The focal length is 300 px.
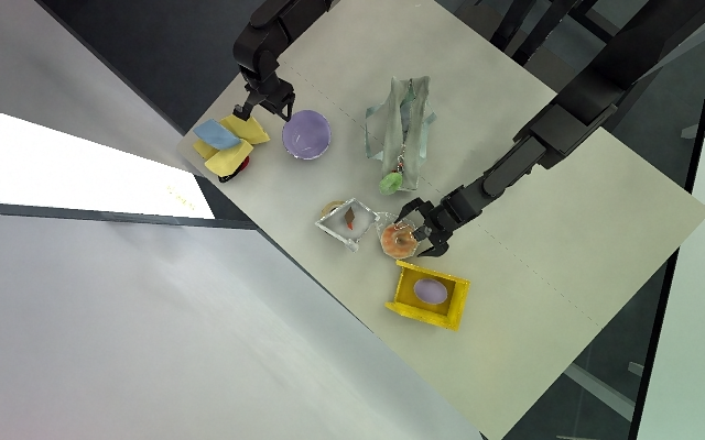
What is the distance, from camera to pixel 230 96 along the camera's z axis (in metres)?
0.880

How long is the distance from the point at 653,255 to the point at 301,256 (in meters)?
0.901

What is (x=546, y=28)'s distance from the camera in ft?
2.826

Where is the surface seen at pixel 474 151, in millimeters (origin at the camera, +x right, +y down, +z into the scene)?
(327, -185, 810)

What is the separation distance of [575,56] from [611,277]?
1351mm

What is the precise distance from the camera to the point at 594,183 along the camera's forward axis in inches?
30.65

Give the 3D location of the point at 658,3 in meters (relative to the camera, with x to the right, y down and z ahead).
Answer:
(0.483, -0.342, 0.476)

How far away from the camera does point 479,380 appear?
776mm

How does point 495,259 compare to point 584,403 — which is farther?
point 584,403

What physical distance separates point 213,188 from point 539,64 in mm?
1710

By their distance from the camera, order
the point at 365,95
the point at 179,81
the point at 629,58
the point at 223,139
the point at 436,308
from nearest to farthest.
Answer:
1. the point at 629,58
2. the point at 223,139
3. the point at 436,308
4. the point at 365,95
5. the point at 179,81

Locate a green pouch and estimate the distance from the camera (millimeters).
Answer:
(399,166), 655 millimeters

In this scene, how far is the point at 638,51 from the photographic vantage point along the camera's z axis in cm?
52.8

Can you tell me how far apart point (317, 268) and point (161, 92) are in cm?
161.2

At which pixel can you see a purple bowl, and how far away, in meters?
(301, 132), 0.844 meters

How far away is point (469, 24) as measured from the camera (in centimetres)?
135.7

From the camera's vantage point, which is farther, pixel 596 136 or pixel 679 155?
pixel 679 155

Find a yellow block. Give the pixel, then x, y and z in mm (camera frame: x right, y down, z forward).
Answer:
(229,161), at (-316, -152, 776)

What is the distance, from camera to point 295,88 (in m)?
0.864

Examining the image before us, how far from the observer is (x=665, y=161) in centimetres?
148.1
